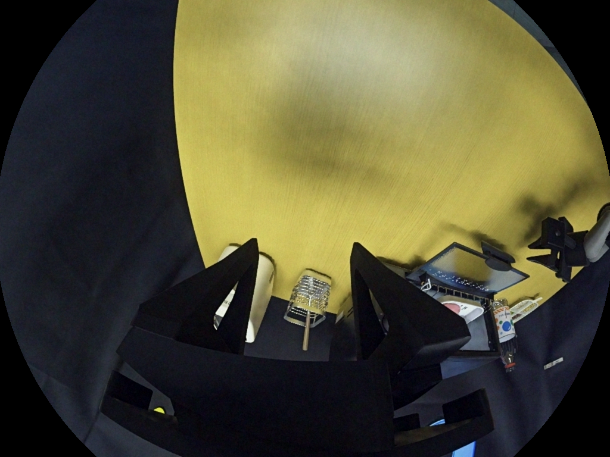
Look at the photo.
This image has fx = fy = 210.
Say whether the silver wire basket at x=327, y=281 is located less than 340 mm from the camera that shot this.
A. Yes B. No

B

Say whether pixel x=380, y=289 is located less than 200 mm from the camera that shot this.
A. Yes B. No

A

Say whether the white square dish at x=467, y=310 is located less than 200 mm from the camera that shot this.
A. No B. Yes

A

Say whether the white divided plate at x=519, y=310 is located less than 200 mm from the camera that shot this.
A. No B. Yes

A

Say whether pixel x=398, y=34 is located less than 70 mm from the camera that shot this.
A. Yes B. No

B

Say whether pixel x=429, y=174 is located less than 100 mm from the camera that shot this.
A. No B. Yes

A

